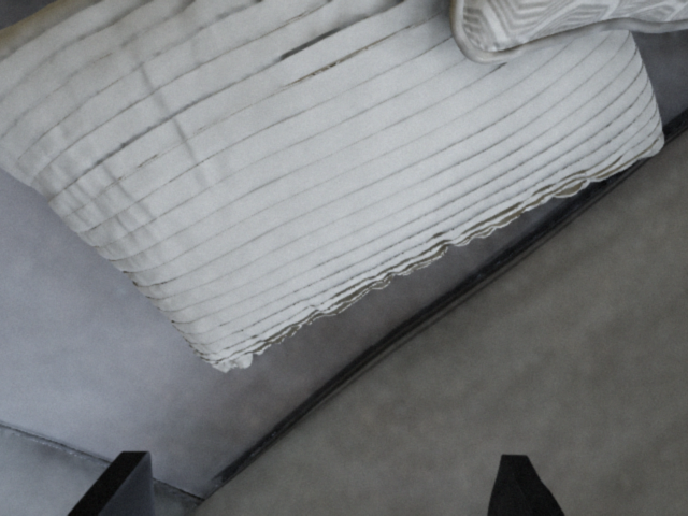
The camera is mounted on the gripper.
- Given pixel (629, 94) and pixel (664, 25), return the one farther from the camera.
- pixel (629, 94)
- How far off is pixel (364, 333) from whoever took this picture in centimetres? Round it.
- 49 centimetres
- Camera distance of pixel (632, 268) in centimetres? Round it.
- 35 centimetres
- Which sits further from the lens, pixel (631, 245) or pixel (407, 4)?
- pixel (631, 245)
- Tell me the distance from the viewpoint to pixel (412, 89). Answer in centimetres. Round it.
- 22 centimetres
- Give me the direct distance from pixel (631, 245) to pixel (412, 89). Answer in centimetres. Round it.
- 26 centimetres
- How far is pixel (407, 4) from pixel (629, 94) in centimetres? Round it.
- 17 centimetres
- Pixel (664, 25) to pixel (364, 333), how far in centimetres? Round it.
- 37 centimetres
